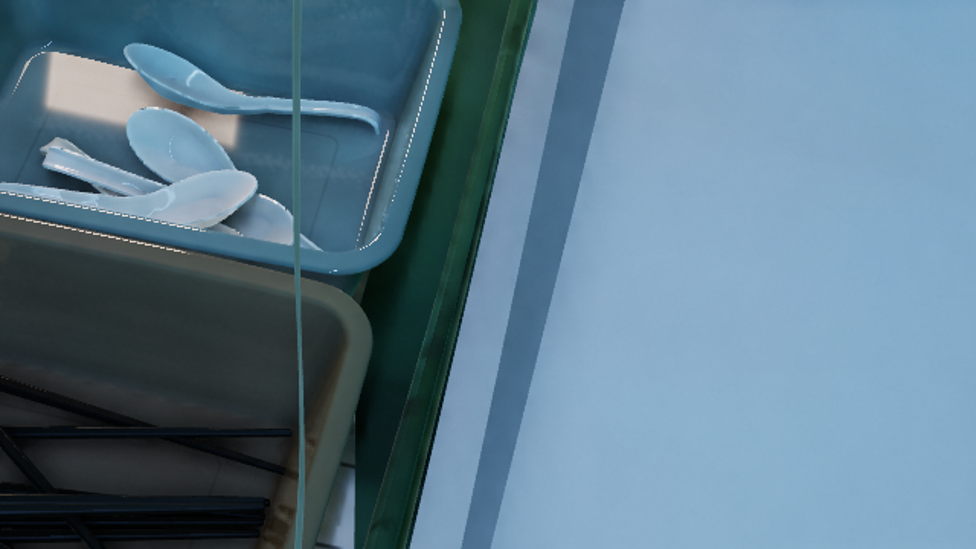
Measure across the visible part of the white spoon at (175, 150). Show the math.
Real size ~ 3.9 cm
Opposite edges: (154, 172), (199, 126)
Size in the image = sqrt((199 - 154)**2 + (172 - 126)**2) = 64 px
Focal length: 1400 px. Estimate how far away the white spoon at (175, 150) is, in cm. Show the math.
Distance = focal length * real size / size in the image = 1400 * 3.9 / 64 = 85.3 cm
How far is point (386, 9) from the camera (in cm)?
84.9
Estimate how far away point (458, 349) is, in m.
0.801
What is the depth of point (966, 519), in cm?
77.0
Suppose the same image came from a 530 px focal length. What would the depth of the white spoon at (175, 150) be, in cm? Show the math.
Distance = focal length * real size / size in the image = 530 * 3.9 / 64 = 32.3 cm
